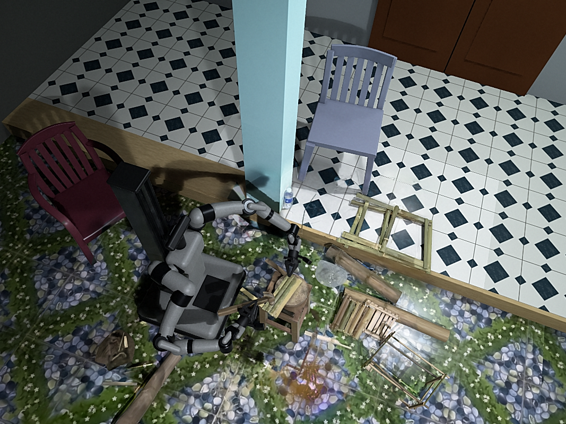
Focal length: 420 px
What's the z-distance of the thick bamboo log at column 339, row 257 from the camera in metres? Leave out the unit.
2.73
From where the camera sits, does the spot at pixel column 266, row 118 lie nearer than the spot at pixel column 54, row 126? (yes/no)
Yes.
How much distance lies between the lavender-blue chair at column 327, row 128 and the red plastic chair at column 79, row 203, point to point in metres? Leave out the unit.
1.60
